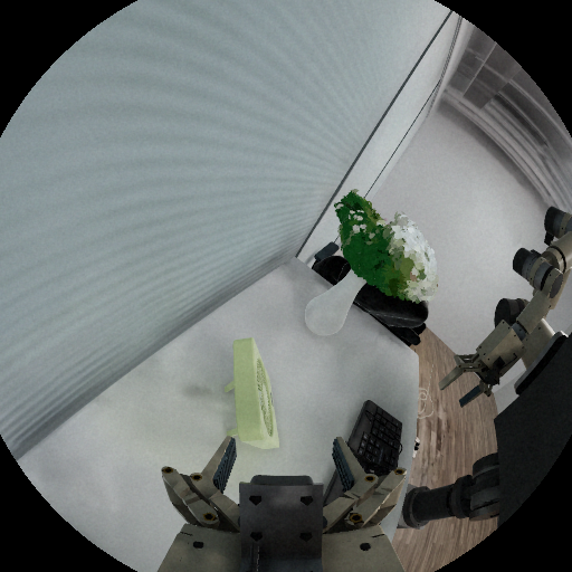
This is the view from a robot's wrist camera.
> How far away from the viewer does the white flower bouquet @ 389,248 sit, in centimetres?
It's 36.9 centimetres away.
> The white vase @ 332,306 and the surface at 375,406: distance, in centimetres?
approx 25.9 centimetres
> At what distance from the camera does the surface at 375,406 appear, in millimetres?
429 millimetres from the camera.
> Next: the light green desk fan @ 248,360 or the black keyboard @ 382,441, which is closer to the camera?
The light green desk fan is closer.
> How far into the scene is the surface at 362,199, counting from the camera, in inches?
Estimated at 19.6 inches.
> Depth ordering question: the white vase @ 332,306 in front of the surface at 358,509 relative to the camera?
No.
